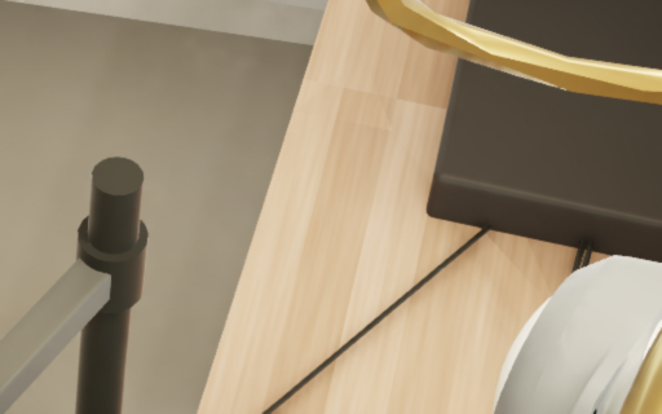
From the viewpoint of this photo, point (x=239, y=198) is 2.77 m away.
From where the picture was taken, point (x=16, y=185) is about 2.75 m away.
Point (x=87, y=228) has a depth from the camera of 1.36 m.
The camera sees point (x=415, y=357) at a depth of 1.76 m.
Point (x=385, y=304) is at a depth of 1.79 m.
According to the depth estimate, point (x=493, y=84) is 1.89 m from the camera.
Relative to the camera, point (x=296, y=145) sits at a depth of 1.89 m.
